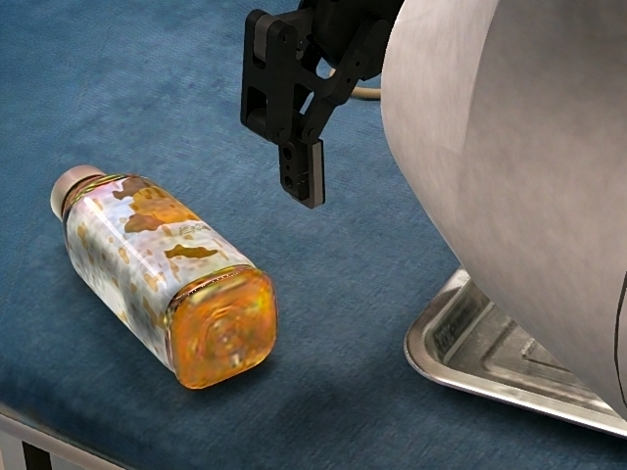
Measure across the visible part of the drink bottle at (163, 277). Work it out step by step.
Physical size ≈ 6.9 cm
Endpoints: (120, 319), (213, 230)
Apparent size = √((213 - 120)² + (319 - 230)²) = 129 px
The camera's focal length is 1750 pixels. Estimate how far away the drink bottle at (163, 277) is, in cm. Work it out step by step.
Depth = focal length · physical size / apparent size = 1750 · 6.9 / 129 = 93.6 cm
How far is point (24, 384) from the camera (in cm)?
92.1
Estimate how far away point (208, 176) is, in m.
1.08
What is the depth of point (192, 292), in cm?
87.2
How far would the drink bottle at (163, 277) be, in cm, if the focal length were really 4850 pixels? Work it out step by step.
Depth = focal length · physical size / apparent size = 4850 · 6.9 / 129 = 259.4 cm
